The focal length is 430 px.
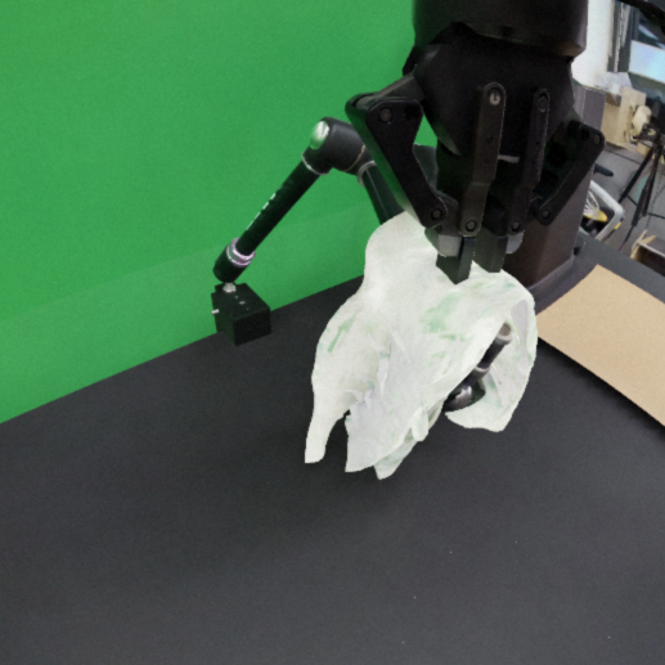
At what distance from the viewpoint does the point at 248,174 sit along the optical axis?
1.670ft

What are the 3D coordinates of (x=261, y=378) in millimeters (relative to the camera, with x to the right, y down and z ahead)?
(-70, 46, 422)

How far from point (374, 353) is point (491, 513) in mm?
174

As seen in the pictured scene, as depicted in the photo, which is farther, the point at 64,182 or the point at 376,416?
the point at 64,182

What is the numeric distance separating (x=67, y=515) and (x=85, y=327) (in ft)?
0.881

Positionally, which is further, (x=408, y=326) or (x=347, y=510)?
(x=347, y=510)

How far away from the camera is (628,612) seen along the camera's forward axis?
0.227 meters

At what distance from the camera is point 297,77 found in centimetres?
47.4

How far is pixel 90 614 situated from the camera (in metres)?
0.218

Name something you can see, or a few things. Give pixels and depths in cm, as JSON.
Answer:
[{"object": "crumpled white cloth", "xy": [407, 359], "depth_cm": 22.3}]

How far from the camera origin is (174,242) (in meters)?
0.494

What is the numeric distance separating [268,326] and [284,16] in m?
0.379

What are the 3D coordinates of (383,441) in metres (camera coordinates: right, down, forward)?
(0.028, 0.058, 0.225)

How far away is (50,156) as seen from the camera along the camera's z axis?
349 millimetres

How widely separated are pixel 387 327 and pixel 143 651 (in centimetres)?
26.2

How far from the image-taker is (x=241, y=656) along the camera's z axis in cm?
21.4

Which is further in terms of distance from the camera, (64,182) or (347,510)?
(64,182)

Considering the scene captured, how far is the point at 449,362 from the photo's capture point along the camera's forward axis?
194mm
